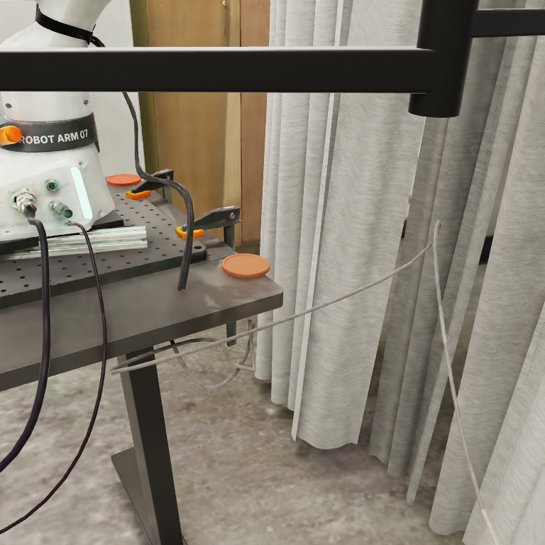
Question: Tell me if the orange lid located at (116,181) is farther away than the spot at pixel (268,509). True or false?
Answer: false

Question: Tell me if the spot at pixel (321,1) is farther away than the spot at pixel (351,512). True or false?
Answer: false

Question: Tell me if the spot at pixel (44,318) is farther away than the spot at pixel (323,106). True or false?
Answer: false

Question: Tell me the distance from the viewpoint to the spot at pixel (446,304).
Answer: 1169 mm

